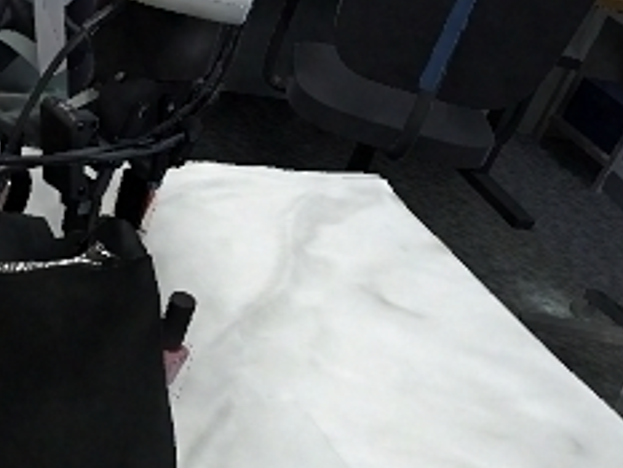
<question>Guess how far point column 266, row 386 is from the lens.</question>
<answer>About 68.1 centimetres.</answer>
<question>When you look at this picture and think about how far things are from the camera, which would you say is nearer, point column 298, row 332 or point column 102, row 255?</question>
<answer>Point column 102, row 255.</answer>
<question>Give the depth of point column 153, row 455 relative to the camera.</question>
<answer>About 45.6 centimetres.</answer>
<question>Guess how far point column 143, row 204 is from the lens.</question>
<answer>About 65.1 centimetres.</answer>
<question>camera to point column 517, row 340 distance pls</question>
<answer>About 86.0 centimetres.</answer>
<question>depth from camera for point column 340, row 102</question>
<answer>About 222.7 centimetres.</answer>
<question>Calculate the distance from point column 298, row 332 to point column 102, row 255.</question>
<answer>About 28.9 centimetres.</answer>
